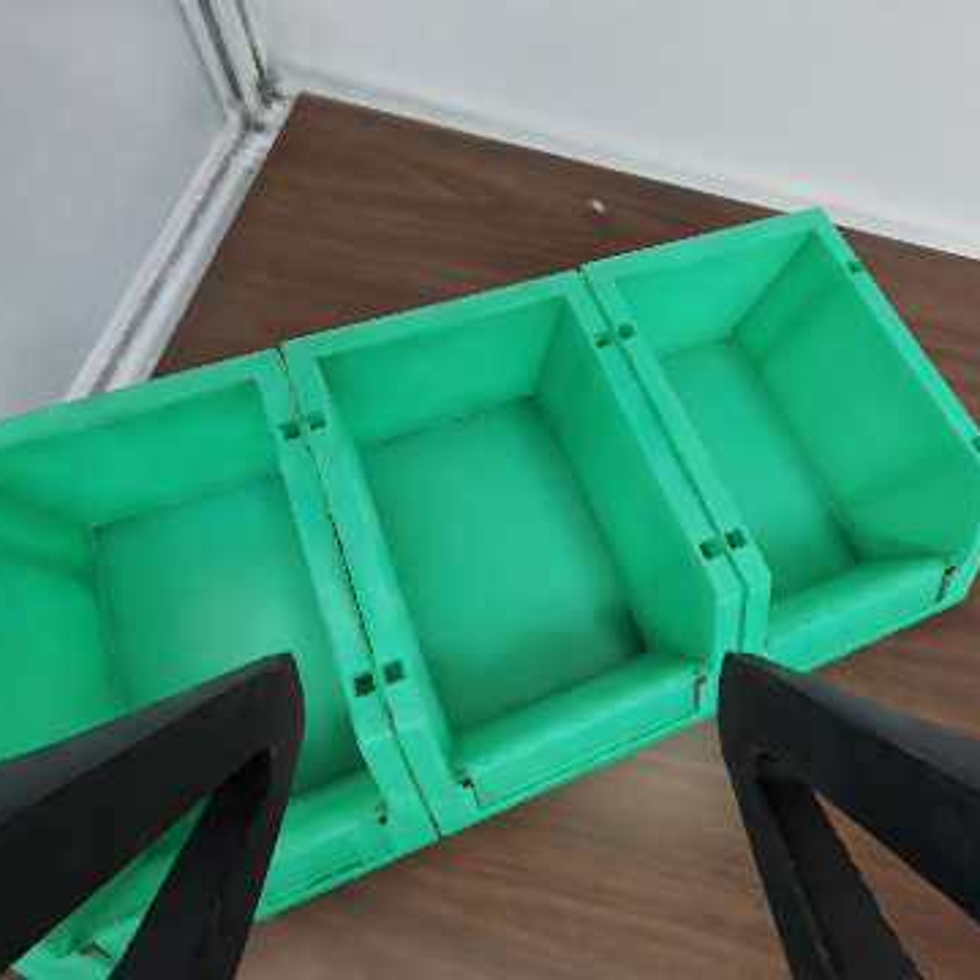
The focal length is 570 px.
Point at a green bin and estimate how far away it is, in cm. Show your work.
Pixel: (894, 466)
Edge pixels: (734, 228), (902, 628)
Apparent size = sqrt((902 - 734)^2 + (628 - 228)^2) = 434 px
Real size: about 18.4 cm
Distance = focal length * real size / apparent size = 570 * 18.4 / 434 = 24.2 cm
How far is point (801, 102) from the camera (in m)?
0.340
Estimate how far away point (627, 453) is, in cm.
21.8
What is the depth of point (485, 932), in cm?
22.0
